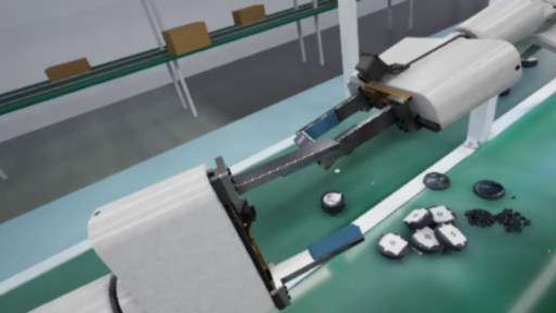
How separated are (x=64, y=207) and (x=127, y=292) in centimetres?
85.3

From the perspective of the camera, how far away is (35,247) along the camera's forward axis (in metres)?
0.752

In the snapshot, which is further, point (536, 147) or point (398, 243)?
point (536, 147)

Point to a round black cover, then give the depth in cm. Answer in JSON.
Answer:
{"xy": [491, 188], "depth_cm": 59.9}

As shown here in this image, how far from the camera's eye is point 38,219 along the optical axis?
0.858m

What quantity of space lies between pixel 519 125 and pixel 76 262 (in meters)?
1.172

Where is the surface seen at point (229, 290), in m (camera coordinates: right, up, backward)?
(-0.040, -0.112, -0.241)

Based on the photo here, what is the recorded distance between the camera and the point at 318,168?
2.630ft

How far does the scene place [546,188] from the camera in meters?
0.584

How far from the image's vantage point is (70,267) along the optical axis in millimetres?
669

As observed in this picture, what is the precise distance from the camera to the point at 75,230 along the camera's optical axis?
77.7 cm

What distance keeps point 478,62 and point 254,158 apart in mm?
700

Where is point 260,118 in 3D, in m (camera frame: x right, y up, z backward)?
(-0.072, 0.153, -1.160)

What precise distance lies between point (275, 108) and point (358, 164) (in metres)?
0.536

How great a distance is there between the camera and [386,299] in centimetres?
46.2

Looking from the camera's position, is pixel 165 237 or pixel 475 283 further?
pixel 475 283

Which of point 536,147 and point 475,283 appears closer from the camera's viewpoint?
point 475,283

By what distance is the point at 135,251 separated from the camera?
203mm
